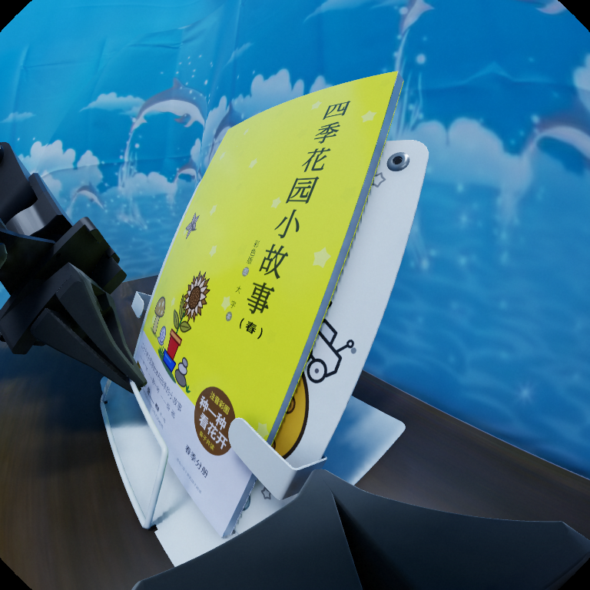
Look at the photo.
Q: Figure out the distance from the fingertips to the yellow book at (299, 183).
A: Around 0.119 m, I'd say.
Q: Are the gripper and the point at (330, 230) aligned to within 0.037 m?
A: Nope
Q: How far off are the gripper fingertips from the point at (132, 385)?
A: My estimate: 0.126 m.
Q: Left or right of the claw is the point at (11, 210)?
A: Left, that's it.
Q: What distance along the pointing axis separates the jaws from the point at (11, 210)?
A: 0.030 m.
Q: Along the gripper frame's vertical axis, how far is the point at (11, 210) from where the gripper points?
A: 0.128 m up in the wrist view.
